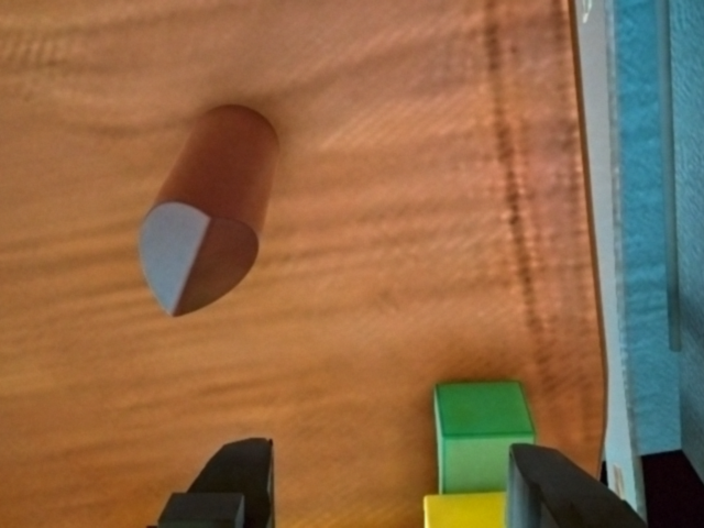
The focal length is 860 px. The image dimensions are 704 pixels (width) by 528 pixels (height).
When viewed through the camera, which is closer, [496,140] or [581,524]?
[581,524]

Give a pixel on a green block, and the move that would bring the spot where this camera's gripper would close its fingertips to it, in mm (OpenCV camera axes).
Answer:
[491,415], offset (37, -3, 79)

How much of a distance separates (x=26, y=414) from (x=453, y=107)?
0.597 feet

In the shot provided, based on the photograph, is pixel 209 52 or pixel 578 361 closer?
pixel 209 52

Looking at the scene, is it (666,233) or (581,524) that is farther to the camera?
(666,233)

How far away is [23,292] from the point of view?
10.96 inches

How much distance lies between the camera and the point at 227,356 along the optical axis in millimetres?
290

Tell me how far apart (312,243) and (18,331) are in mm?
105

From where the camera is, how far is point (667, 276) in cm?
56.6

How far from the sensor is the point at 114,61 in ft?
0.80

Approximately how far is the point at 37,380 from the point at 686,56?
382 millimetres

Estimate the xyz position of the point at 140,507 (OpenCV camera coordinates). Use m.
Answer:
(-0.079, 0.091, 0.320)

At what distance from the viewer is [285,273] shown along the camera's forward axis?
275mm

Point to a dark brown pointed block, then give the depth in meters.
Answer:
(235, 177), 0.203 meters

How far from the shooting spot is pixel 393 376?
0.29 meters

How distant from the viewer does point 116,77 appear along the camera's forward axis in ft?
0.81

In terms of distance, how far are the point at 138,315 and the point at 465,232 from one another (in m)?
0.11

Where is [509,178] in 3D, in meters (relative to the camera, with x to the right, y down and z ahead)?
(0.048, -0.026, 0.260)

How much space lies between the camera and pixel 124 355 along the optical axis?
0.29 meters
